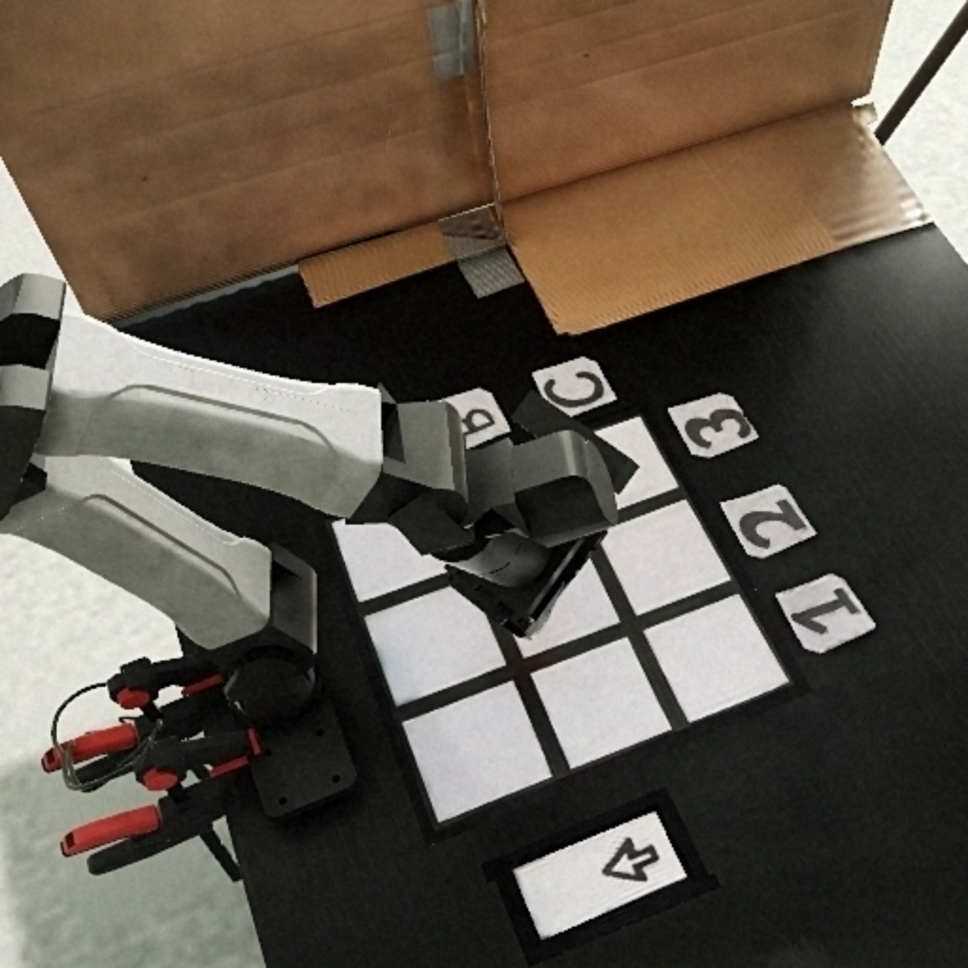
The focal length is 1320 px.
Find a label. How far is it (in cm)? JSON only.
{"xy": [765, 525], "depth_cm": 110.8}
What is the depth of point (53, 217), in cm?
111.7
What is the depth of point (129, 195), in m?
1.131
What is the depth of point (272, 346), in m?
1.236
